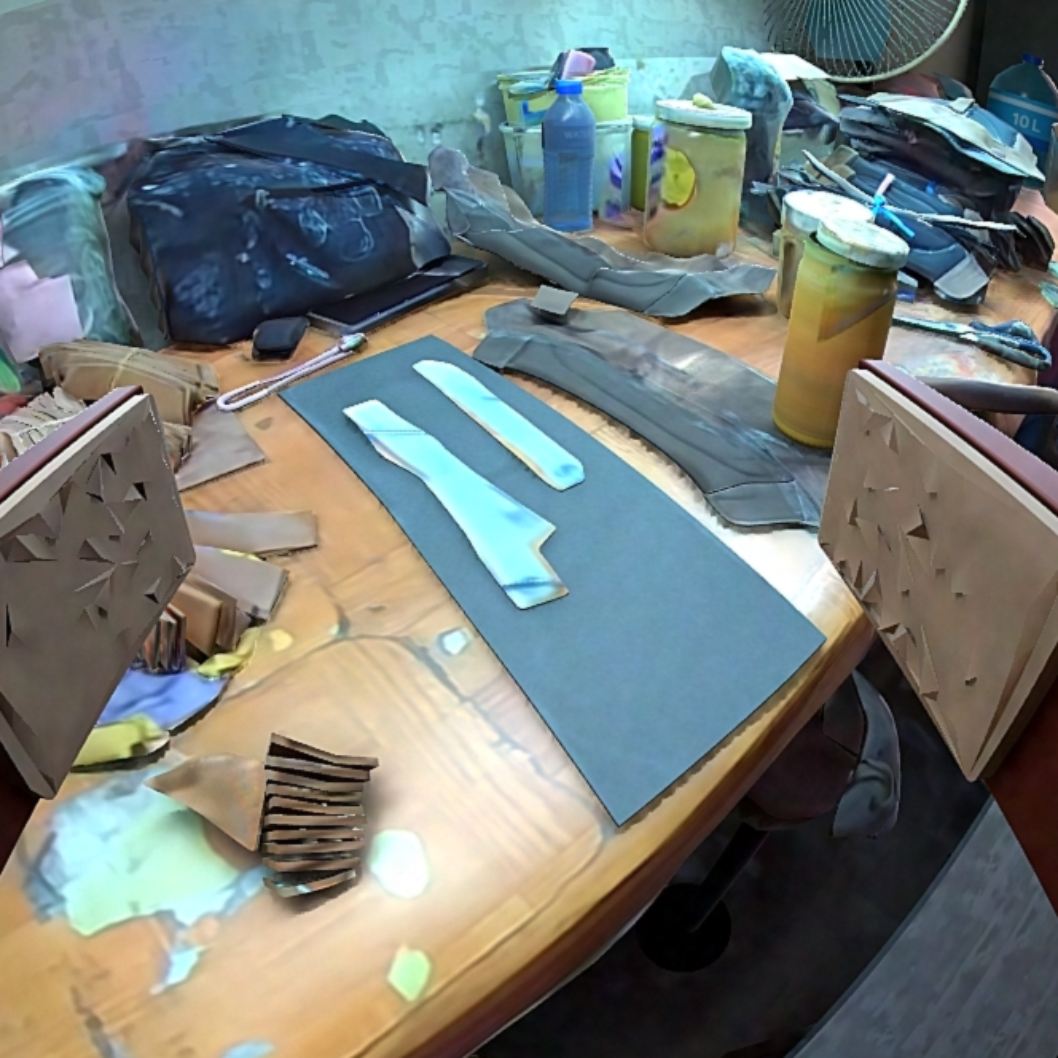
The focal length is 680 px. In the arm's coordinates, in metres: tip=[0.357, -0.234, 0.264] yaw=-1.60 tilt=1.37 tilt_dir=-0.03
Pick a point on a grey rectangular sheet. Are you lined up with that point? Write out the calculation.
Grey rectangular sheet: pixel (636, 642)
Where the gripper would land if lowered vertically: (527, 936)
Gap right in the picture ≈ 0.052 m
Gap up in the picture ≈ 0.129 m
Picture right, in the arm's axes = (cos(yaw), sin(yaw)) = (cos(-1.60), sin(-1.60)) = (-0.029, -1.000)
Picture up, in the arm's axes = (-sin(yaw), cos(yaw)) = (1.000, -0.029)
Move = gap right × picture right + gap up × picture up = 0.052 × (-0.029, -1.000) + 0.129 × (1.000, -0.029) = (0.127, -0.056) m
Goal = tip + move = (0.357, -0.234) + (0.127, -0.056) = (0.484, -0.290) m
Distance to move = √(0.127² + (-0.056)²) = 0.139 m
Lined up (within 0.02 m)? 0.139 ≥ 0.02, so no
